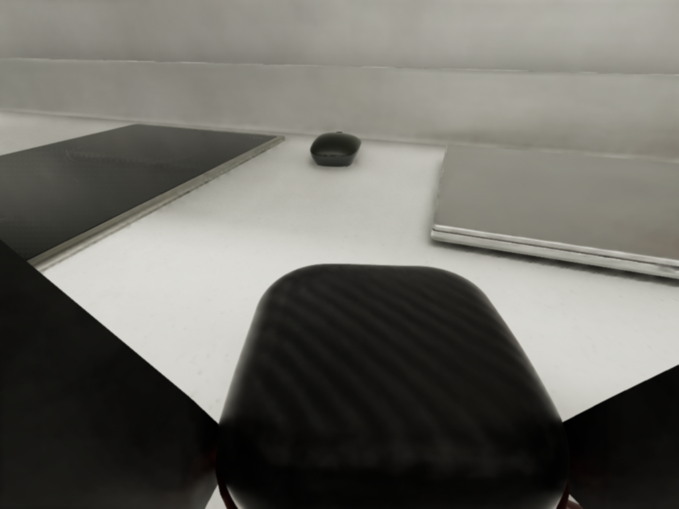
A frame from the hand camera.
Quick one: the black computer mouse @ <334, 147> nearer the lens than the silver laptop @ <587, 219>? Nope.
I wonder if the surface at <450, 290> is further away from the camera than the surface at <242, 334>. Nope.
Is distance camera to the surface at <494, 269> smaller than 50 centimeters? Yep.
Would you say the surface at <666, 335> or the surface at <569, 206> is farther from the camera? The surface at <569, 206>.
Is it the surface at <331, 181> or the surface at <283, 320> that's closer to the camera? The surface at <283, 320>.
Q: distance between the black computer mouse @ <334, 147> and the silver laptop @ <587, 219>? 26.0 centimeters.
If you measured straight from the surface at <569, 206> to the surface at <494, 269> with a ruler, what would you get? 9.8 centimeters.
